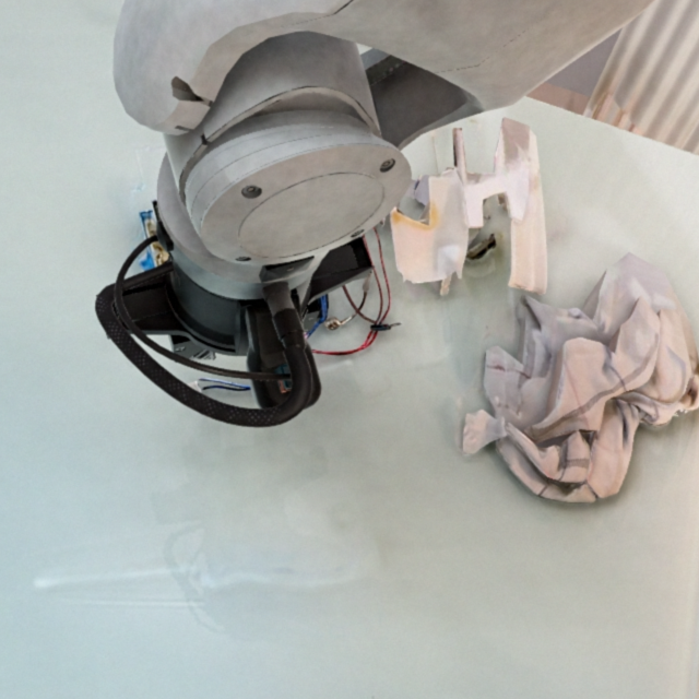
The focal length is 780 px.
What distance is the spot at (303,265) from the camera at? Answer in a sentence.

I'd estimate 12.0 inches.

Say the depth of the crumpled beige cloth @ (592,401). Tell me briefly.

Approximately 20.7 inches.

How far off is the spot at (609,371) from whoever took this picture? Tell me briefly.

Looks like 20.6 inches.

So how far away from us is the bent off-white sheet @ (458,203) in this picture? Tell me briefly.

Approximately 22.5 inches.

is the camera less than 20 inches away from the spot at (517,2)
(Y/N)

Y.

